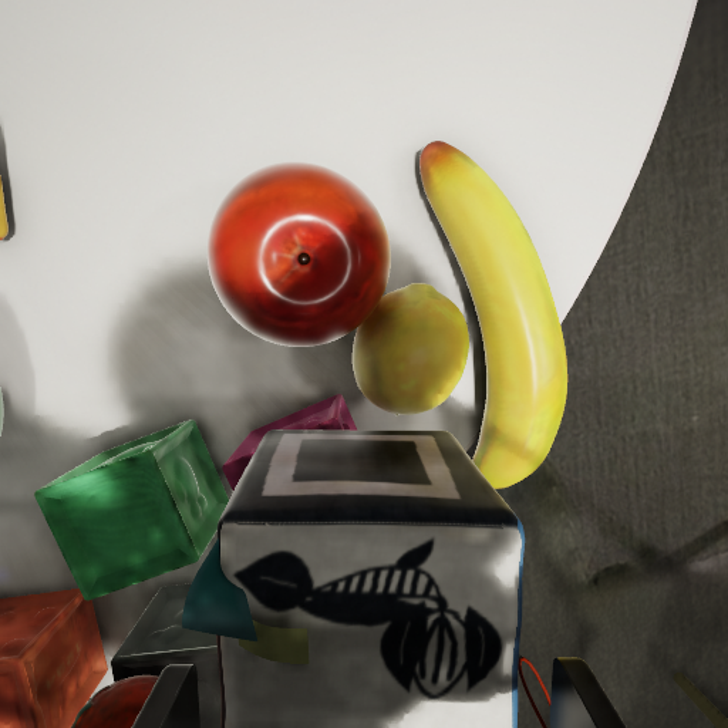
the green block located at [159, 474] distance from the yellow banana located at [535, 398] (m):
0.17
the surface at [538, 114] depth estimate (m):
0.22
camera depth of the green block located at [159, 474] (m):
0.19
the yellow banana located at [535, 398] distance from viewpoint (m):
0.20
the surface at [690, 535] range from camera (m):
1.05
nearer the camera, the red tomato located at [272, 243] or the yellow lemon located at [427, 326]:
red tomato
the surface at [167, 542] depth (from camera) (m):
0.20
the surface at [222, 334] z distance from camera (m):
0.24
